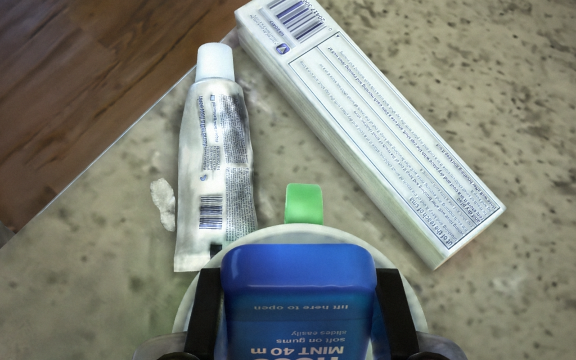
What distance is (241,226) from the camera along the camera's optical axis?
28.5 centimetres

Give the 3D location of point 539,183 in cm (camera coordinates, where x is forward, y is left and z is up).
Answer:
(30.4, -11.6, -0.2)

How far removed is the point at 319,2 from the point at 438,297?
0.159 metres

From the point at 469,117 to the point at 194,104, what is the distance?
0.131 meters

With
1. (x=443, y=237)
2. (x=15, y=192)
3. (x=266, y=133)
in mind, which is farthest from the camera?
(x=15, y=192)

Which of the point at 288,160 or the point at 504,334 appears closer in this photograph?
the point at 504,334

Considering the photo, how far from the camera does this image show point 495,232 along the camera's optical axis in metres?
0.295

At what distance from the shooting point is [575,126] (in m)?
0.316

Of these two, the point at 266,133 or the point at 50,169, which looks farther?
the point at 50,169

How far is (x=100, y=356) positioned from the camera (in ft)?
0.891

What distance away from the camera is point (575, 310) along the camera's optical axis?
11.18 inches

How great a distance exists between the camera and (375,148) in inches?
10.84

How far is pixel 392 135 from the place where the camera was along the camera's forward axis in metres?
0.278

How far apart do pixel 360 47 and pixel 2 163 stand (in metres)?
1.047

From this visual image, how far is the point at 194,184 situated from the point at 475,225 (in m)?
0.120

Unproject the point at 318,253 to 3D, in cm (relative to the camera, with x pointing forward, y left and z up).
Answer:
(17.1, -0.8, -1.9)

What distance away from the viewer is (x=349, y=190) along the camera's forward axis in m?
0.301
